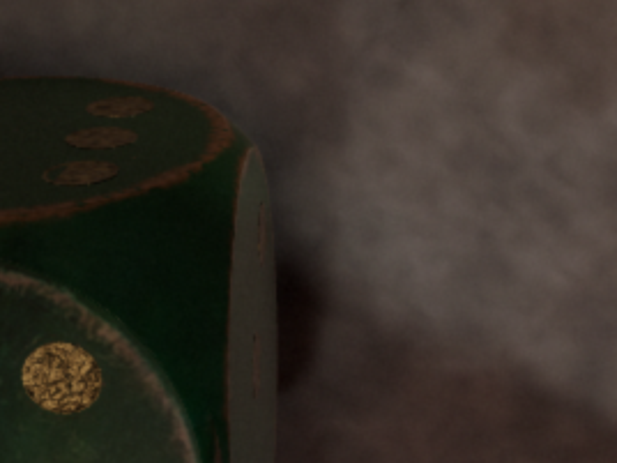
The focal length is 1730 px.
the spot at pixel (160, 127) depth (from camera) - 17.5 centimeters
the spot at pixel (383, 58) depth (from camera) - 19.3 centimeters
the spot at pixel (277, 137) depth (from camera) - 19.7 centimeters
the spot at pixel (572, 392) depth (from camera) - 20.6 centimeters
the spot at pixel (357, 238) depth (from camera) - 20.1 centimeters
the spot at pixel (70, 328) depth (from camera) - 15.3 centimeters
